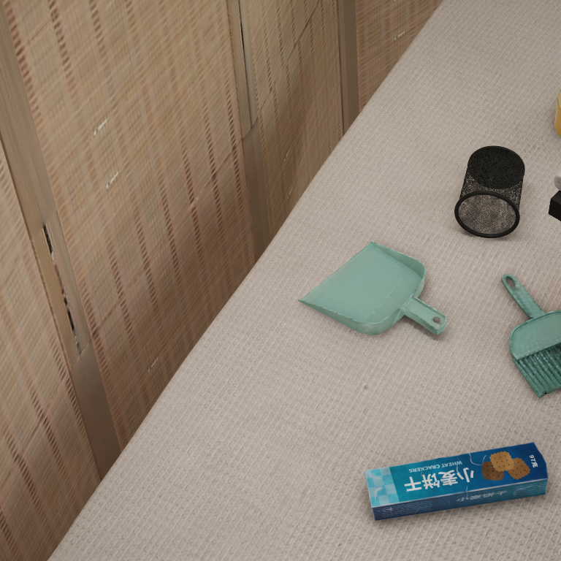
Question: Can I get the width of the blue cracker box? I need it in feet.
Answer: 0.2 ft.

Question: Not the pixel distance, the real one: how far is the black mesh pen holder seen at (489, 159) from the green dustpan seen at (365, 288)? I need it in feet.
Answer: 0.9 ft.

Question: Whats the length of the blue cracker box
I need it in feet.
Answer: 0.7 ft.

